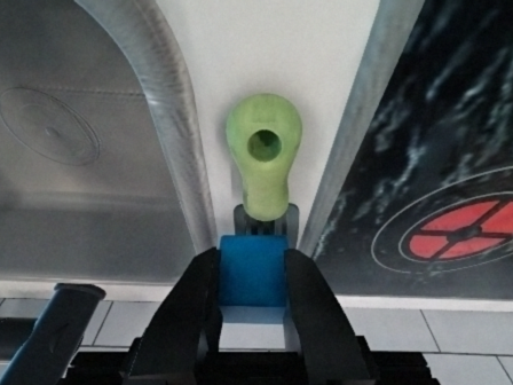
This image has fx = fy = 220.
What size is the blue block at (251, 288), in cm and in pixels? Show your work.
Actual span ≈ 3.9 cm
Endpoints: (251, 324), (253, 235)
Apparent span = sqrt((253 - 251)^2 + (324 - 235)^2) = 89 px
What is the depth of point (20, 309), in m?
0.198
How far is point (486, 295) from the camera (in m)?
0.175
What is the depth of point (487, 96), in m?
0.064
